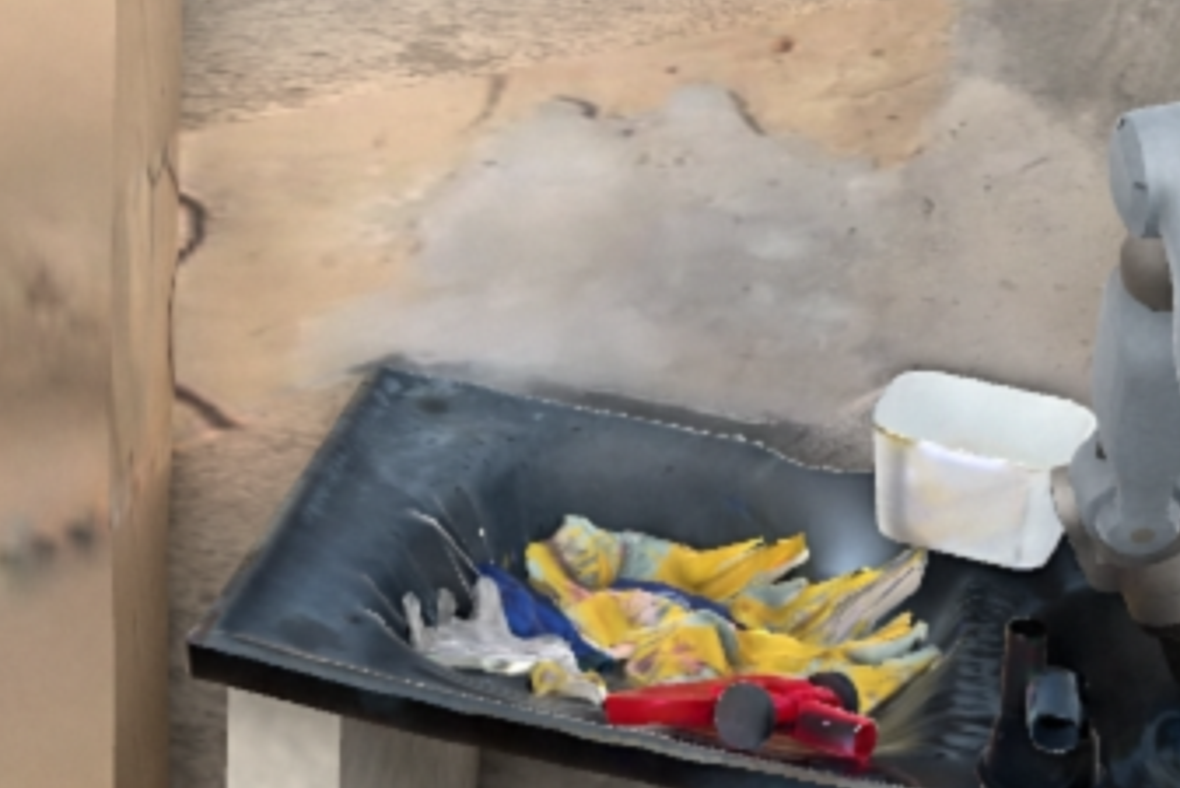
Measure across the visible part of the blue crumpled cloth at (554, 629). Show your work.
Actual size ~ 11.4 cm
Endpoints: (501, 597), (615, 667)
Apparent size = sqrt((615 - 501)**2 + (667 - 597)**2) = 134 px
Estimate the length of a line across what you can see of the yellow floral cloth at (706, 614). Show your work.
Actual size ~ 31.9 cm
Endpoints: (549, 597), (923, 639)
Apparent size = sqrt((923 - 549)**2 + (639 - 597)**2) = 376 px
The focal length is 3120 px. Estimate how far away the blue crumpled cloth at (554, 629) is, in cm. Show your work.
Depth = focal length * actual size / apparent size = 3120 * 11.4 / 134 = 265.4 cm
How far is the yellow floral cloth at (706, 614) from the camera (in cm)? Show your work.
Depth = focal length * actual size / apparent size = 3120 * 31.9 / 376 = 264.7 cm
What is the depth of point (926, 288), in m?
2.716
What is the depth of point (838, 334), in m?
2.755
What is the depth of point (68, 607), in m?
2.901
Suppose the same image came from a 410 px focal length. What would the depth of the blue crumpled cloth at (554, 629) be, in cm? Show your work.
Depth = focal length * actual size / apparent size = 410 * 11.4 / 134 = 34.9 cm
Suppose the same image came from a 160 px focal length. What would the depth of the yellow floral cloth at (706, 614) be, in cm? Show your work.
Depth = focal length * actual size / apparent size = 160 * 31.9 / 376 = 13.6 cm
